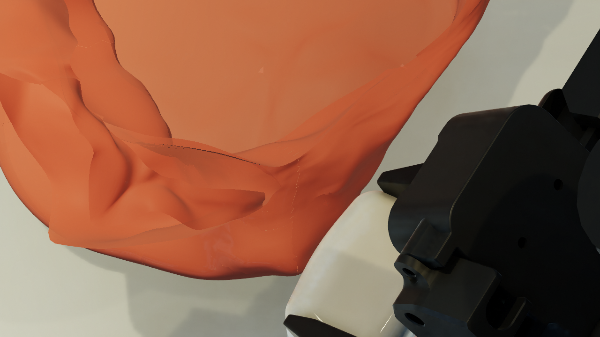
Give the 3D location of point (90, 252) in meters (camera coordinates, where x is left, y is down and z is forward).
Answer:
(0.089, 0.036, 0.801)

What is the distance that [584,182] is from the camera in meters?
0.454

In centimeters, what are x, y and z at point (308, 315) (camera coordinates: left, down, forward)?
(-0.3, 4.9, 62.3)

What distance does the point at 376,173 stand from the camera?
31.97 inches

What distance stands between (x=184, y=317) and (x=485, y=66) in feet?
0.573

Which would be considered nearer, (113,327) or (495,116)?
(495,116)

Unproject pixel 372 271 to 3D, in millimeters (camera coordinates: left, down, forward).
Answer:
(-24, 34, 627)

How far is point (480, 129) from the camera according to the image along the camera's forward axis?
51.3 cm

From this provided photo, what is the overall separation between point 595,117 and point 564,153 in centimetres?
5.8

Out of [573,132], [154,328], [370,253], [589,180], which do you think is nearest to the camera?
[589,180]

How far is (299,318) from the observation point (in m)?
0.614

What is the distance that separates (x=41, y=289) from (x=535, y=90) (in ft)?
0.757

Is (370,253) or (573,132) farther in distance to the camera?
(370,253)

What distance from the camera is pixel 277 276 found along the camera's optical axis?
31.24 inches

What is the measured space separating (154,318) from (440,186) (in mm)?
302

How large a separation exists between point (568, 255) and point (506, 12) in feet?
1.126

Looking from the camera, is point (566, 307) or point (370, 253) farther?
point (370, 253)

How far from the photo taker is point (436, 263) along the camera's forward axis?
494mm

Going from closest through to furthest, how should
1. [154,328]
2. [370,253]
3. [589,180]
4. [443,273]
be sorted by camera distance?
[589,180], [443,273], [370,253], [154,328]

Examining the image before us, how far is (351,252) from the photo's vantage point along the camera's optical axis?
63.0cm

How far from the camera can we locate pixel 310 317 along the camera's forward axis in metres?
0.623

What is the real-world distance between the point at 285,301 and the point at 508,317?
0.300 metres

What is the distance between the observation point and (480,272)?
1.616 ft
